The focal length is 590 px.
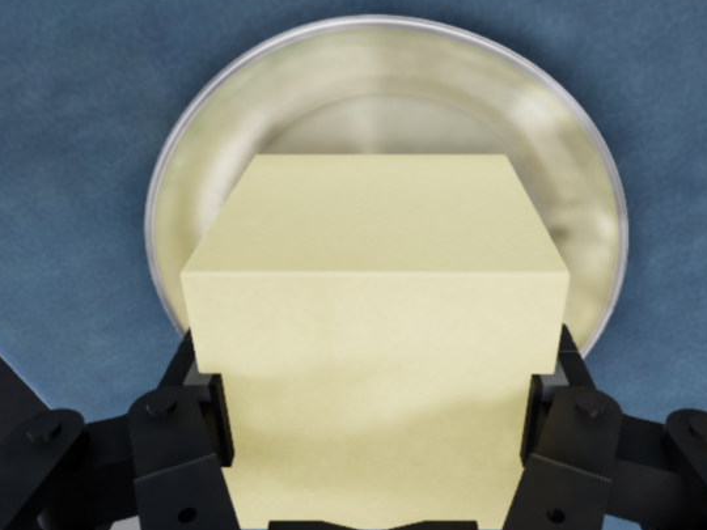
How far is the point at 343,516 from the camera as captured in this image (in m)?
0.14

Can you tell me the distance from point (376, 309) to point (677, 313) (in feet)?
0.42

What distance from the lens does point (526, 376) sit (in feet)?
0.38

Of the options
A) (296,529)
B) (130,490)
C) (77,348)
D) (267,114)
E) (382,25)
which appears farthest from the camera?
(77,348)

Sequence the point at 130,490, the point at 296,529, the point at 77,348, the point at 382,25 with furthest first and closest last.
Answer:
1. the point at 77,348
2. the point at 382,25
3. the point at 130,490
4. the point at 296,529

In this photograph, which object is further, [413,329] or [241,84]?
[241,84]

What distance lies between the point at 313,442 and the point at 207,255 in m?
0.05

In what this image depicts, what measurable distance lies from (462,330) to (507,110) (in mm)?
75

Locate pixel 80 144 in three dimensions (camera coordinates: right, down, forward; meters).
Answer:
(-0.077, -0.034, 0.174)

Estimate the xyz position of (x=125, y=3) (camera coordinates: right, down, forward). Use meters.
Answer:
(-0.058, -0.067, 0.155)

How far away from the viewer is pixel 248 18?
155 mm

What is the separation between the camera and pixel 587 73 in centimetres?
15.5

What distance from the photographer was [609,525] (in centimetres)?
23.8

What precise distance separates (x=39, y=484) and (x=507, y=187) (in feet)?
0.36

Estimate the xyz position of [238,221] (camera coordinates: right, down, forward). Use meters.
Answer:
(-0.024, -0.009, 0.128)

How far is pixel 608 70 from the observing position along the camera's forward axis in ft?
0.51

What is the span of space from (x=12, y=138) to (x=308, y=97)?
8.6 cm

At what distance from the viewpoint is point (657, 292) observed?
0.609 ft

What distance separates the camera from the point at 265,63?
0.483 ft

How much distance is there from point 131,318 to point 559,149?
145mm

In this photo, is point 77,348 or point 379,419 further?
point 77,348

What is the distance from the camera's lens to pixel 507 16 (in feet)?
0.49

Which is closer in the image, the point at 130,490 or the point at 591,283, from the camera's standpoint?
the point at 130,490
